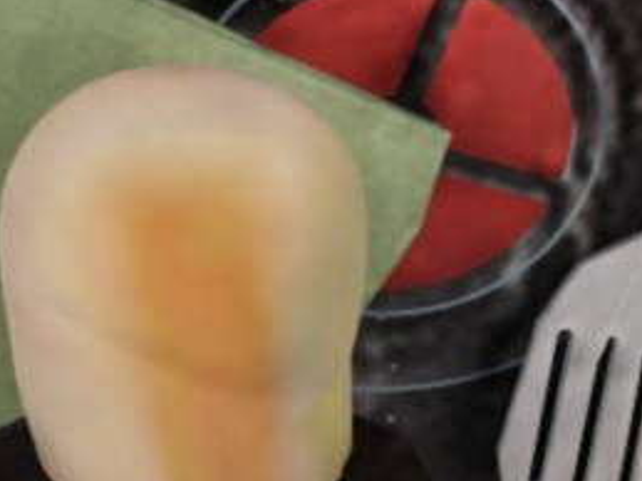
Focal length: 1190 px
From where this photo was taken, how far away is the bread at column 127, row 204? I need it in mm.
106 millimetres
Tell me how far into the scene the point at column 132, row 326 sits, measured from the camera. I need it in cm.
11.2 centimetres
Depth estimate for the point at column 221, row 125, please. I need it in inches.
4.2 inches
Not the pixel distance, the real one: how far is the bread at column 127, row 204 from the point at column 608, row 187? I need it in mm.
95 millimetres
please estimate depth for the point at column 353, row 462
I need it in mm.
134 millimetres
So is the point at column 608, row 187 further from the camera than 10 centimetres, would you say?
yep
